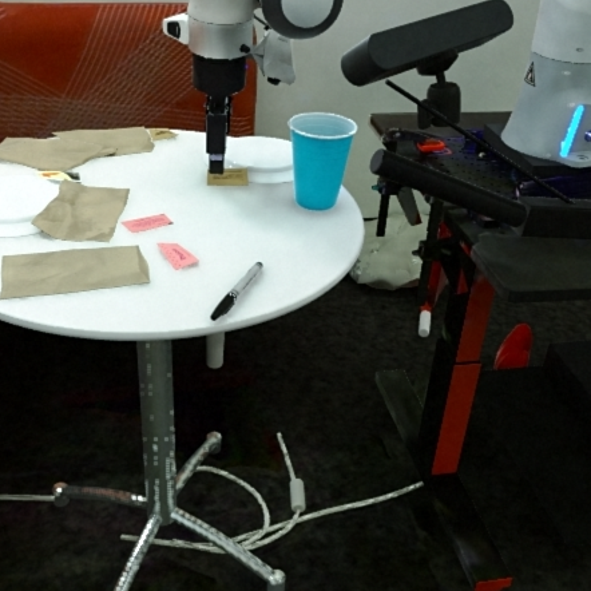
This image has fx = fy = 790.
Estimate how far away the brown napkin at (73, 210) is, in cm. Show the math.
Physical size ~ 9.6 cm
Edges: (45, 206), (118, 218)
Size in the image = sqrt((118 - 45)**2 + (218 - 206)**2) = 74 px
Distance from the camera = focal length * physical size / size in the image = 790 * 9.6 / 74 = 102.5 cm
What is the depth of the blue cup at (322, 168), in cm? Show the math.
Physical size ~ 14.0 cm
Edges: (322, 112), (322, 209)
Size in the image = 209 - 112 = 97 px
Distance from the camera = focal length * physical size / size in the image = 790 * 14.0 / 97 = 114.0 cm
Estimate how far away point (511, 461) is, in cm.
173.6
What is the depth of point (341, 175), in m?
1.116
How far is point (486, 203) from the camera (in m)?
0.619
